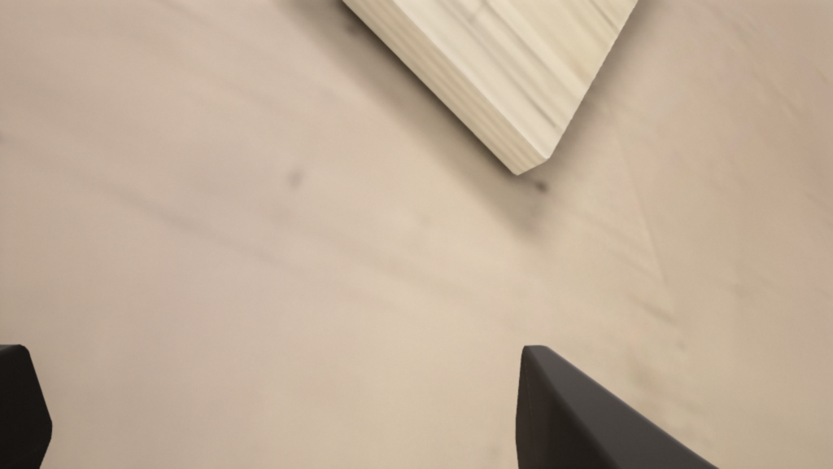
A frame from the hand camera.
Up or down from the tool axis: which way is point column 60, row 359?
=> down
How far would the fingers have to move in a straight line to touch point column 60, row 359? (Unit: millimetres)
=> 108mm
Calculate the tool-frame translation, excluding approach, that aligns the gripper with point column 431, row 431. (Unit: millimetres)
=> right by 22mm, down by 98mm
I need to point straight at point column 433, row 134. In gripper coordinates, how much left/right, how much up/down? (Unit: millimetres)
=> right by 23mm, down by 23mm
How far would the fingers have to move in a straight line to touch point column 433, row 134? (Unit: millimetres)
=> 172mm
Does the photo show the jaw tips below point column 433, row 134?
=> yes
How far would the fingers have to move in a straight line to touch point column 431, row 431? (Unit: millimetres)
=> 139mm
